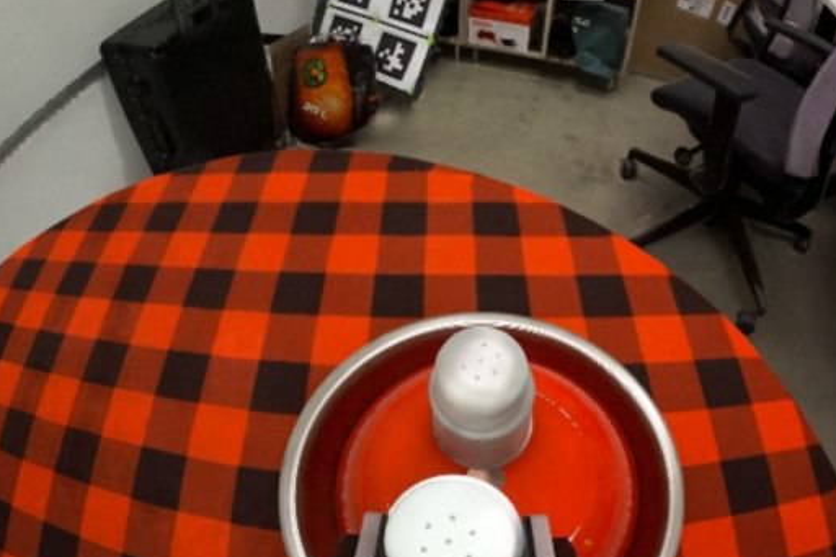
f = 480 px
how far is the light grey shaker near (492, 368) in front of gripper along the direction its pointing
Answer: Roughly 3.0 centimeters
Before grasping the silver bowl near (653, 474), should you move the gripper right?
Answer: Yes
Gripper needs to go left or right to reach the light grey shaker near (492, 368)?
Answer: Right
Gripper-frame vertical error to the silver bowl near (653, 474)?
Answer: 6.1 centimeters down
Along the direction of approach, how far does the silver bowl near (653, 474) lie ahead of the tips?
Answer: Roughly 8.3 centimeters
